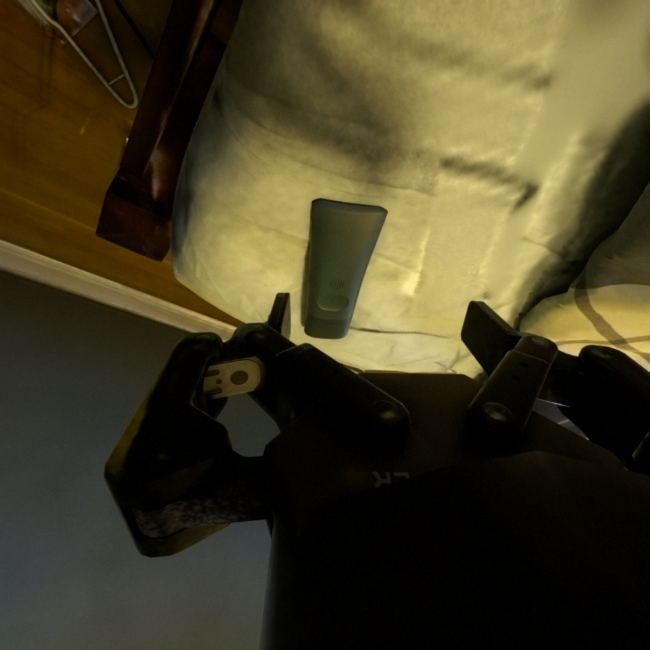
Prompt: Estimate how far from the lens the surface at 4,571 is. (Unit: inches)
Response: about 35.9 inches

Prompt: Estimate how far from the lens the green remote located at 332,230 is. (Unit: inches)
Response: about 8.8 inches

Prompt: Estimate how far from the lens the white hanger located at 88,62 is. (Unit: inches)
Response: about 26.6 inches

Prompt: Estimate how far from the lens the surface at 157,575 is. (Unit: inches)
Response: about 44.0 inches

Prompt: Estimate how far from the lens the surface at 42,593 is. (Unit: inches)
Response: about 37.1 inches

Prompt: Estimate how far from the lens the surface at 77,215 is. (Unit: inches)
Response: about 41.7 inches

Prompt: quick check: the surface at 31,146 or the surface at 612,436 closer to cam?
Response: the surface at 612,436

